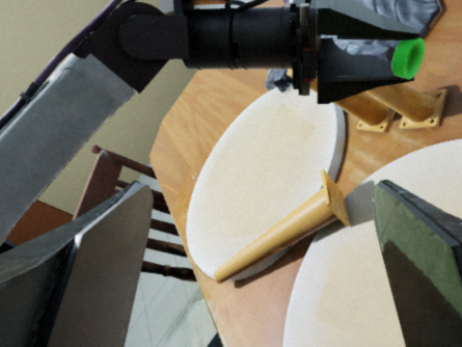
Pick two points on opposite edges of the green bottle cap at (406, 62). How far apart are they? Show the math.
Real size ≈ 3.0 cm
Edges: (402, 77), (413, 39)
Apparent size = √((413 - 402)² + (77 - 39)²) = 40 px
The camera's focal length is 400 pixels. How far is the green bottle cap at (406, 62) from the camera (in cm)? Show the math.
Distance from the camera = focal length · real size / apparent size = 400 · 3.0 / 40 = 30.0 cm
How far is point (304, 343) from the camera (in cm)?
50.6
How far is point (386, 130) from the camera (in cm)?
61.5
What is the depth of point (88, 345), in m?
0.097
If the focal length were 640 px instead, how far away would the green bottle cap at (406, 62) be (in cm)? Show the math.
Distance from the camera = focal length · real size / apparent size = 640 · 3.0 / 40 = 48.0 cm
